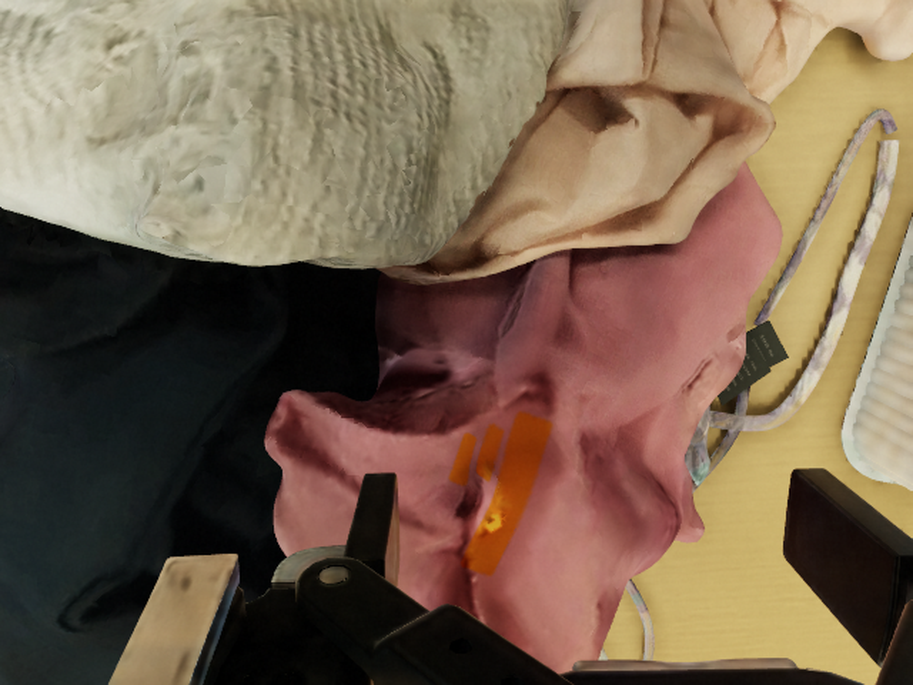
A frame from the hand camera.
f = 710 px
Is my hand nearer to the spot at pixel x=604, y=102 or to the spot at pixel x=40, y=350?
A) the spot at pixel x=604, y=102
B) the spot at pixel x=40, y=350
A
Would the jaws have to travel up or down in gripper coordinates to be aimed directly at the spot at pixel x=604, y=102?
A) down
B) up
B
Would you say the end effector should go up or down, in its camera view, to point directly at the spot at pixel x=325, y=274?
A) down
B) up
B
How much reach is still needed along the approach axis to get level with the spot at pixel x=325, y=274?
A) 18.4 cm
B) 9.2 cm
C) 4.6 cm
B
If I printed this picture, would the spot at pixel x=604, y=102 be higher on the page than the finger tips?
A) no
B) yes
B
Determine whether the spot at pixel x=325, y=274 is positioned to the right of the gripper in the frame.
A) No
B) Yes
A
